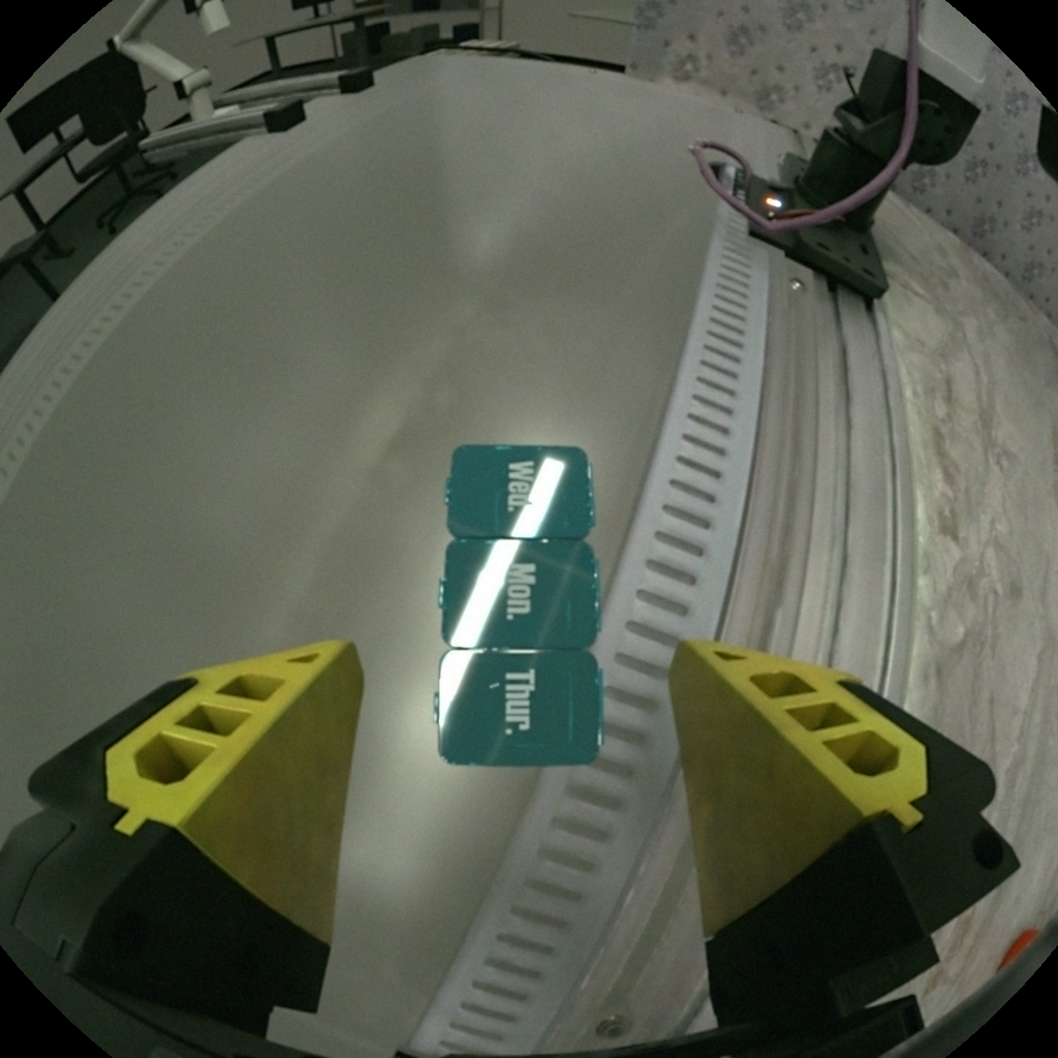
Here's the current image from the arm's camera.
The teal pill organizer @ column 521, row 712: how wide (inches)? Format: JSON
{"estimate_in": 1.6}
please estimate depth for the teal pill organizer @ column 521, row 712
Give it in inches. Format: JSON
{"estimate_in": 4.1}
